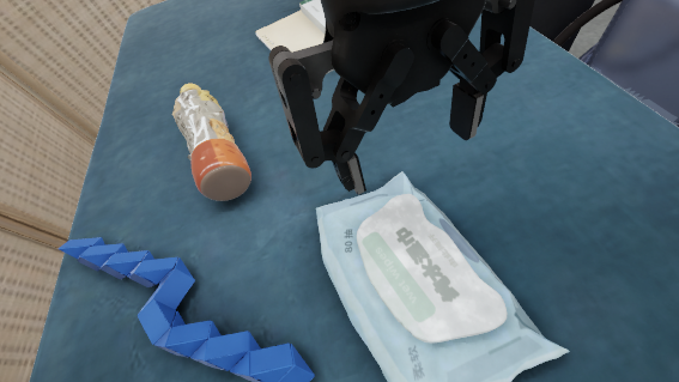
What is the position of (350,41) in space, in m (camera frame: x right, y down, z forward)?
(0.005, -0.065, 0.126)

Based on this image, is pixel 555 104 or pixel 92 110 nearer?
pixel 555 104

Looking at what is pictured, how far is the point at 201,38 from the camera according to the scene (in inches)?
23.80

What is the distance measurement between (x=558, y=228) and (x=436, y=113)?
0.619 feet

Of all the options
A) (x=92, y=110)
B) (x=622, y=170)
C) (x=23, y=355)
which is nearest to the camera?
(x=622, y=170)

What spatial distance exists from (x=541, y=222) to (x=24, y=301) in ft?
3.099

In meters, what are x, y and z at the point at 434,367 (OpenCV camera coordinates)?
(0.065, 0.121, 0.187)

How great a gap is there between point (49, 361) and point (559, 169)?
54.7 centimetres

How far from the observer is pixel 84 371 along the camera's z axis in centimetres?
26.4

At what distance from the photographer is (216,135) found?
33.5 cm

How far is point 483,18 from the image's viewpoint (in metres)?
0.171

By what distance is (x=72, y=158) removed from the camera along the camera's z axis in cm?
89.7

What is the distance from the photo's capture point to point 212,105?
0.381 meters

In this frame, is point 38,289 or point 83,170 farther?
point 83,170

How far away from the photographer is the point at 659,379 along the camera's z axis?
7.30 inches

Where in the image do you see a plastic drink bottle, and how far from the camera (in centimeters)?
(214,180), 30.6 centimeters

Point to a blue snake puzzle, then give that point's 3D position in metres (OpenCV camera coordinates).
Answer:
[268, 369], at (-0.053, 0.134, 0.207)

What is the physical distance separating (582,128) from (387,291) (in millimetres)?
292

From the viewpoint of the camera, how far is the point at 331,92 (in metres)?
0.426
